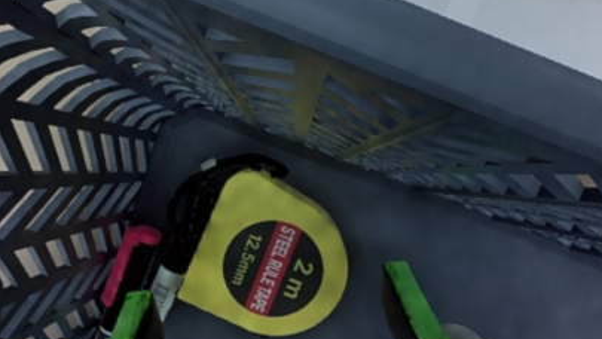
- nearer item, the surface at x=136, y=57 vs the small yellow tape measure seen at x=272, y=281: the surface at x=136, y=57
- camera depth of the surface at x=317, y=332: 16.6 cm
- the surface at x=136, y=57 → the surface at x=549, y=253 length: 17.1 cm
